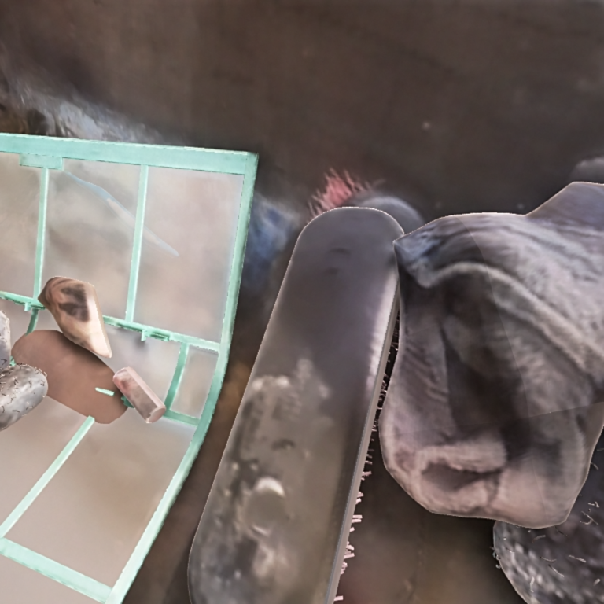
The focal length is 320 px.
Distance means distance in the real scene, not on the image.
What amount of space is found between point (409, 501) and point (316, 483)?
64 millimetres

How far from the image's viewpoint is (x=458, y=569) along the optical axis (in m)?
0.142

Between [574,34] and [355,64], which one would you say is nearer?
[574,34]

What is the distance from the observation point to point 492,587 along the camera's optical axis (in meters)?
0.138

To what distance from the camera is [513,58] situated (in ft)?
0.421

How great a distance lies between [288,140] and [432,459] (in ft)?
0.588

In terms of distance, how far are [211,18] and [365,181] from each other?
132mm

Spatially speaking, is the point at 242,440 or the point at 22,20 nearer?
the point at 242,440

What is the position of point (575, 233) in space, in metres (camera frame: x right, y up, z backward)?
(0.092, 0.023, -0.109)

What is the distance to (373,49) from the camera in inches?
5.96

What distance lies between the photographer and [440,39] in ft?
0.451

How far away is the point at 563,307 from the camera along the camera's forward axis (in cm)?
10.2

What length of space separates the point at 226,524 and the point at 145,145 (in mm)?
215

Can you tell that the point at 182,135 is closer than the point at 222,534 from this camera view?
No

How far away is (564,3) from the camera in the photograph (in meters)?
0.116

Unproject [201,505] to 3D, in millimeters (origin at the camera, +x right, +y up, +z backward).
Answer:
(-57, -116, -185)

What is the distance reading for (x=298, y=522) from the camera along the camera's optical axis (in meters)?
0.115

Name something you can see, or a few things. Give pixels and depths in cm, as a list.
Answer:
- grey rag [527, 429]: 10.6 cm
- grey scrub brush [327, 384]: 13.1 cm
- small pinkish-grey bar [152, 407]: 19.1 cm
- beige scrap [70, 306]: 21.4 cm
